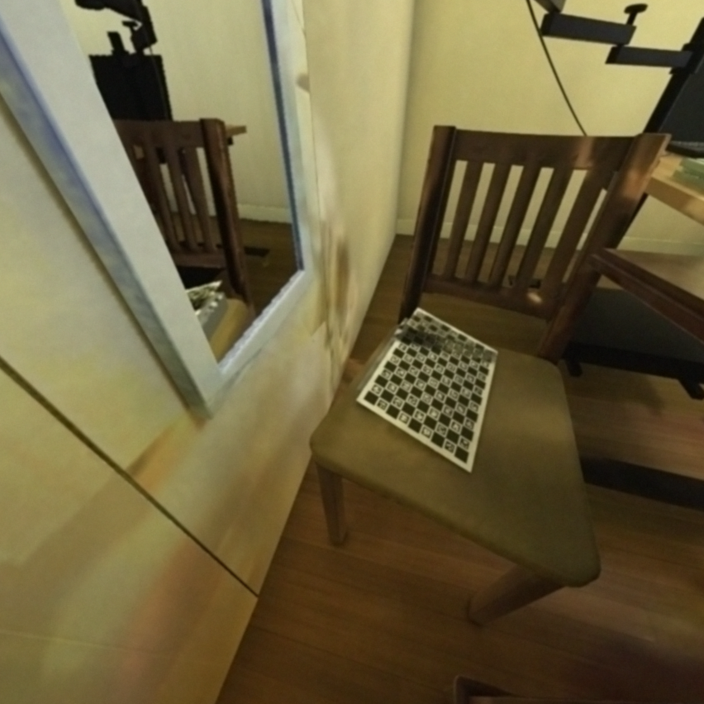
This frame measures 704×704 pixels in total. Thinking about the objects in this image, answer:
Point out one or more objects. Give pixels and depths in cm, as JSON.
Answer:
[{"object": "chair", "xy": [515, 467], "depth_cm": 42.5}, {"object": "checkered board", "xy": [425, 390], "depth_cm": 49.2}]

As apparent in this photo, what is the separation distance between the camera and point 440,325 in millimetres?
611

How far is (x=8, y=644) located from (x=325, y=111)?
85.1 centimetres

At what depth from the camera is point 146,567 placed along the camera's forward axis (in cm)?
35.3

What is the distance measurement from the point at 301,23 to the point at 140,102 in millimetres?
424

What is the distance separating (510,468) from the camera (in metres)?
0.424

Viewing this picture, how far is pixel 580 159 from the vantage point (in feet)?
1.498

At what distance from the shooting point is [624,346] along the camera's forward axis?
0.973m

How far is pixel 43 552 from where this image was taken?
0.244m

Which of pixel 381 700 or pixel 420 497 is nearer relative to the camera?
pixel 420 497

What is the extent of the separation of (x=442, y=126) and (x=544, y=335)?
1.478ft

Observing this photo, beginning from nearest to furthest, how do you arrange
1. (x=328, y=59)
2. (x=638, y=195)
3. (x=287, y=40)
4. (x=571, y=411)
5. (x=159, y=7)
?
(x=159, y=7), (x=287, y=40), (x=638, y=195), (x=328, y=59), (x=571, y=411)

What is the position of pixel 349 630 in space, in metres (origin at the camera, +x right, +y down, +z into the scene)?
(-0.004, 0.602, 0.665)

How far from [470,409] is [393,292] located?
4.255 feet

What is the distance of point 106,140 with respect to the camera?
199 millimetres

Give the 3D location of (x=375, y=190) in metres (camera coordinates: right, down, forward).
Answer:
(0.110, -0.740, 1.269)

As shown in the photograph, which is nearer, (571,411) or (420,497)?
(420,497)

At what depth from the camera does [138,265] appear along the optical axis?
24.0 centimetres
